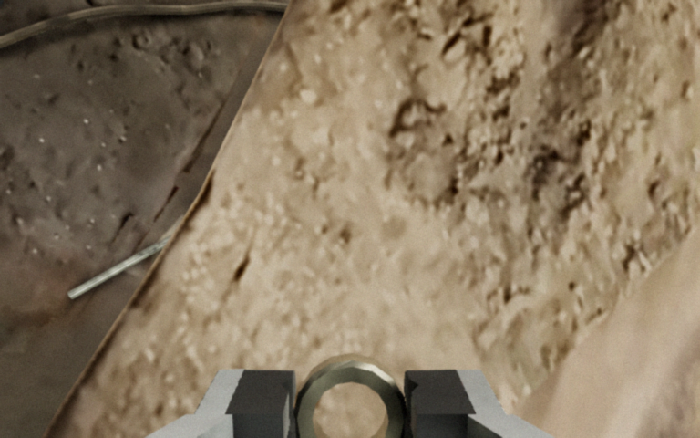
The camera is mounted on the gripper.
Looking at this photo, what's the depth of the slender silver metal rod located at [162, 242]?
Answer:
52.7 cm
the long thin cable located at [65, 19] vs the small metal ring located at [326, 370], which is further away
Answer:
The long thin cable
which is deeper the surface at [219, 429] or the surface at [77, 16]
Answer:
The surface at [77, 16]
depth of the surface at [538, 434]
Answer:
6.9 cm
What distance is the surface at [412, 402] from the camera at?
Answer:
8.0 cm
